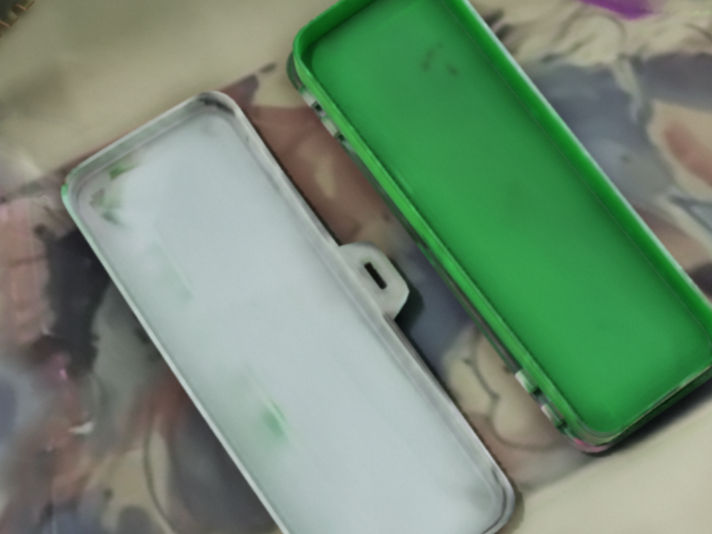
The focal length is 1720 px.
The distance from the camera to the point at (378, 294) comes out to 65.1 cm.
The range from the camera to the point at (157, 246) is 66.8 cm.
The range from the camera to the white pencil case lid seen at (410, 507) is 63.7 cm.
The z-distance from the camera to the green plastic case seen at (437, 87) is 68.4 cm.
The z-distance from the camera to the point at (587, 200) is 67.0 cm.
